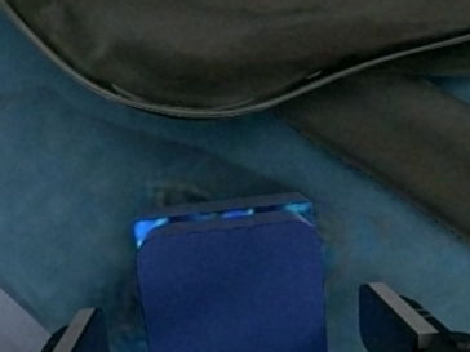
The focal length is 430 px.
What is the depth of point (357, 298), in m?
0.185
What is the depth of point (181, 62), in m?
0.110
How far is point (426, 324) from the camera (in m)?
0.111
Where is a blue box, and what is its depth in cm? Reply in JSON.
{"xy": [191, 266], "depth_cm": 13.8}
